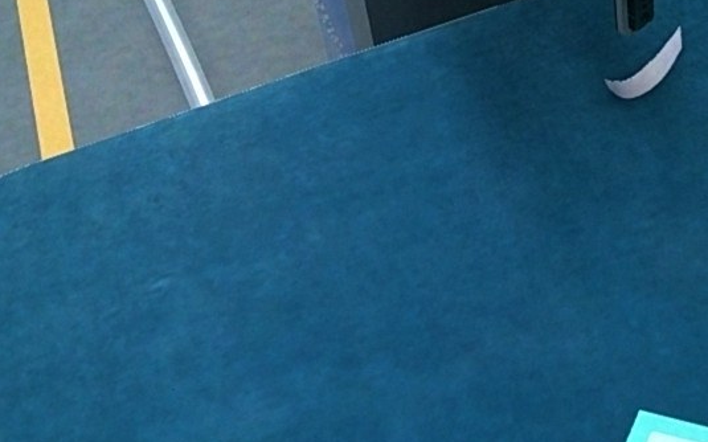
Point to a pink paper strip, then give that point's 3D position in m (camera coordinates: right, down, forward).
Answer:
(637, 82), at (0.183, -0.089, 1.071)

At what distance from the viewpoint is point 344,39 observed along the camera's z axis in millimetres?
1746

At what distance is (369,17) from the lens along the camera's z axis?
1.31 meters

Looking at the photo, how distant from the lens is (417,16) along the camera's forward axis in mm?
1324

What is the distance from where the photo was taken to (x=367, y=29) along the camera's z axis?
134.8 cm
